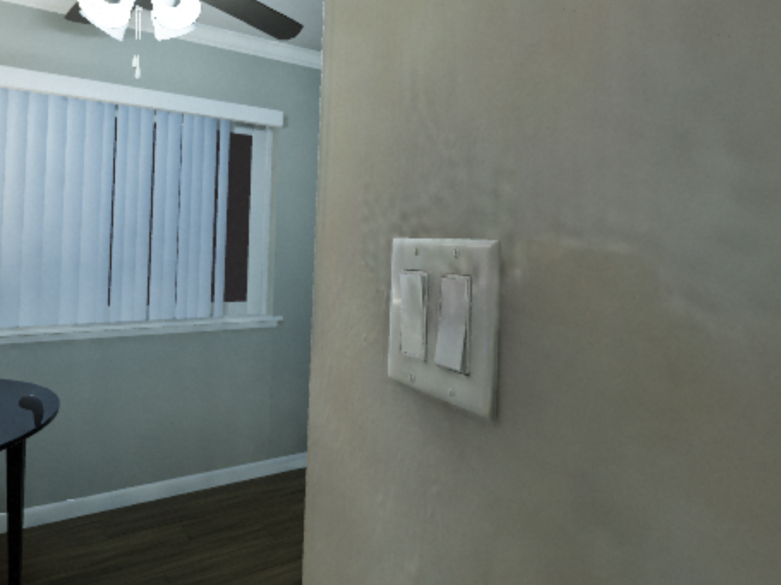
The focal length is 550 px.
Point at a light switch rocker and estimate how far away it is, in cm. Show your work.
Location: (457, 301)
Endpoints: (449, 367), (455, 279)
Apparent size = √((455 − 449)² + (367 − 279)²) = 88 px
Real size ≈ 6.1 cm
Distance from the camera = focal length × real size ÷ apparent size = 550 × 6.1 ÷ 88 = 38.1 cm
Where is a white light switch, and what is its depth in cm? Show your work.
Location: (469, 390)
Endpoints: (442, 399), (446, 238)
Apparent size = √((446 − 442)² + (399 − 238)²) = 161 px
Real size ≈ 11.6 cm
Distance from the camera = focal length × real size ÷ apparent size = 550 × 11.6 ÷ 161 = 39.6 cm
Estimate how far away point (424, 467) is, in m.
0.416
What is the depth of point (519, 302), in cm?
34.5
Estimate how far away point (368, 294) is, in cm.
49.2
